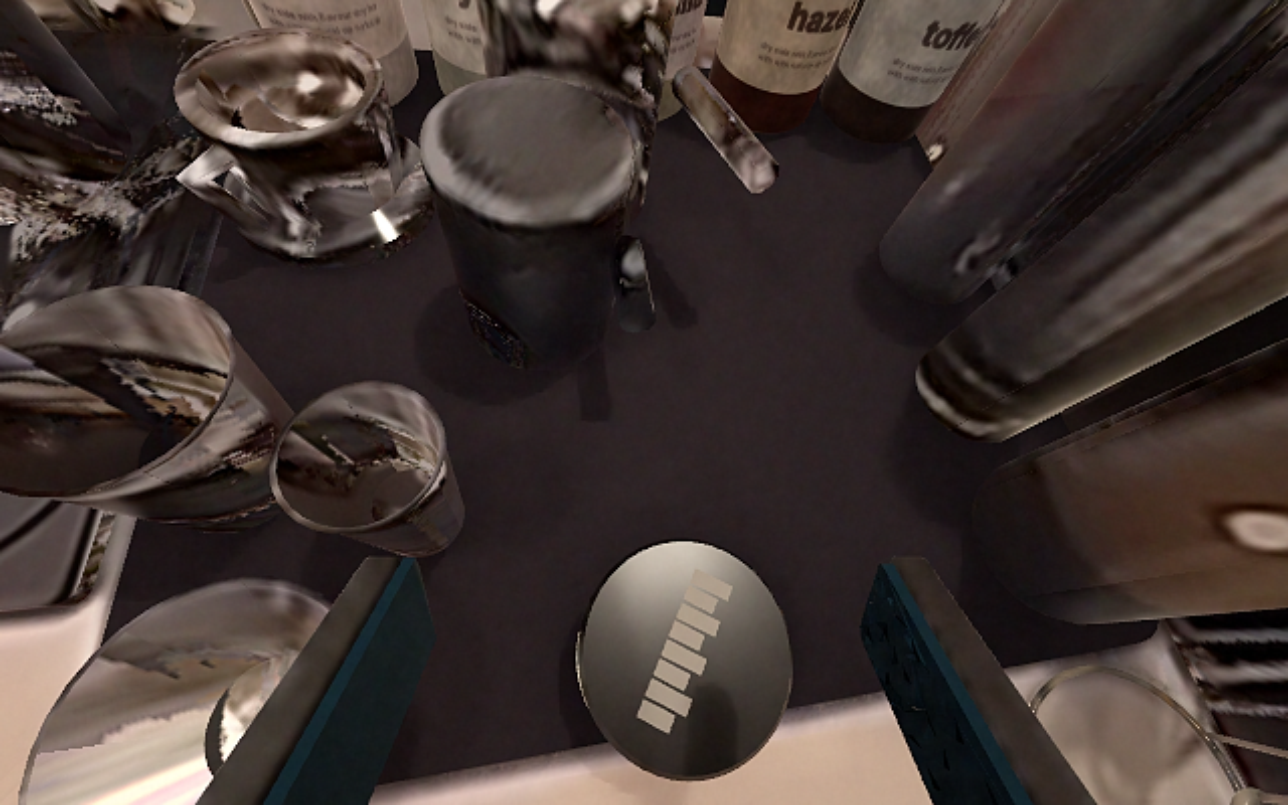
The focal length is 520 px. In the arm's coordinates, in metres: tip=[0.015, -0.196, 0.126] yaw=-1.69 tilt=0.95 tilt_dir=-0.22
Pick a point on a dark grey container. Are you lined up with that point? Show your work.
Dark grey container: pixel (504, 186)
Going straight down, the gripper lands at: (613, 625)
Offset right in the picture ≈ -0.039 m
Offset up in the picture ≈ 0.115 m
Picture right, in the arm's axes = (cos(yaw), sin(yaw)) = (cos(-1.69), sin(-1.69)) = (-0.119, -0.993)
Picture up, in the arm's axes = (-sin(yaw), cos(yaw)) = (0.993, -0.119)
Move = offset right × picture right + offset up × picture up = -0.039 × (-0.119, -0.993) + 0.115 × (0.993, -0.119) = (0.119, 0.025) m
Goal = tip + move = (0.015, -0.196) + (0.119, 0.025) = (0.134, -0.171) m
Distance to move = √(0.119² + 0.025²) = 0.122 m
Lined up (within 0.02 m)? 0.122 ≥ 0.02, so no
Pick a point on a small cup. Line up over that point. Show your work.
Small cup: pixel (361, 479)
Going straight down, the gripper lands at: (613, 625)
Offset right in the picture ≈ -0.082 m
Offset up in the picture ≈ 0.044 m
Picture right, in the arm's axes = (cos(yaw), sin(yaw)) = (cos(-1.69), sin(-1.69)) = (-0.119, -0.993)
Picture up, in the arm's axes = (-sin(yaw), cos(yaw)) = (0.993, -0.119)
Move = offset right × picture right + offset up × picture up = -0.082 × (-0.119, -0.993) + 0.044 × (0.993, -0.119) = (0.053, 0.076) m
Goal = tip + move = (0.015, -0.196) + (0.053, 0.076) = (0.068, -0.120) m
Distance to move = √(0.053² + 0.076²) = 0.093 m
Lined up already (within 0.02 m)? 0.093 ≥ 0.02, so no
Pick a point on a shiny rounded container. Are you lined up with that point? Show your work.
Shiny rounded container: pixel (260, 119)
Going straight down, the gripper lands at: (613, 625)
Offset right in the picture ≈ -0.153 m
Offset up in the picture ≈ 0.195 m
Picture right, in the arm's axes = (cos(yaw), sin(yaw)) = (cos(-1.69), sin(-1.69)) = (-0.119, -0.993)
Picture up, in the arm's axes = (-sin(yaw), cos(yaw)) = (0.993, -0.119)
Move = offset right × picture right + offset up × picture up = -0.153 × (-0.119, -0.993) + 0.195 × (0.993, -0.119) = (0.212, 0.129) m
Goal = tip + move = (0.015, -0.196) + (0.212, 0.129) = (0.227, -0.067) m
Distance to move = √(0.212² + 0.129²) = 0.248 m
Lined up (within 0.02 m)? 0.248 ≥ 0.02, so no
